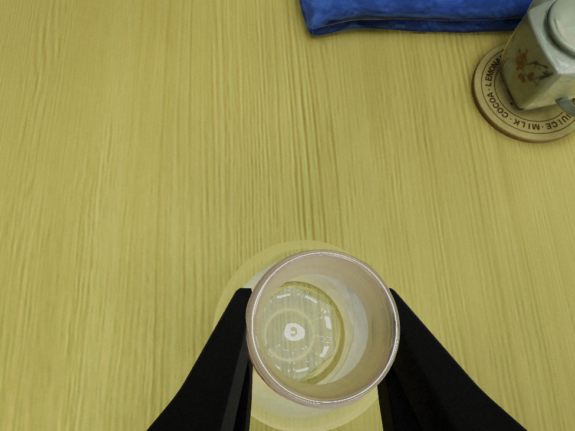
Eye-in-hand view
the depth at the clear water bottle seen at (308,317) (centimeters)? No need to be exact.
28
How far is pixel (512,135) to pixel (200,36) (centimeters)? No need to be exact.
28
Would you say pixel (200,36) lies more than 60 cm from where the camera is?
No.
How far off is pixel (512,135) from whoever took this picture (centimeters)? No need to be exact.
34
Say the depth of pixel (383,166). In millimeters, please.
339
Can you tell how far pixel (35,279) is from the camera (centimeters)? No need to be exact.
31
